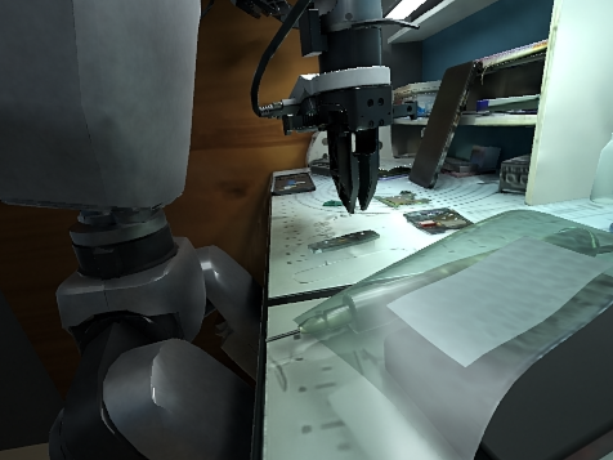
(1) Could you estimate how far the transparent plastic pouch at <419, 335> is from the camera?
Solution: 12.0 centimeters.
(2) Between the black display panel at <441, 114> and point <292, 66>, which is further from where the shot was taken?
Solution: Point <292, 66>.
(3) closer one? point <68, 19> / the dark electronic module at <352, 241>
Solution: Point <68, 19>.
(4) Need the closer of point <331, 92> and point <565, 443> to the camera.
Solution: Point <565, 443>.
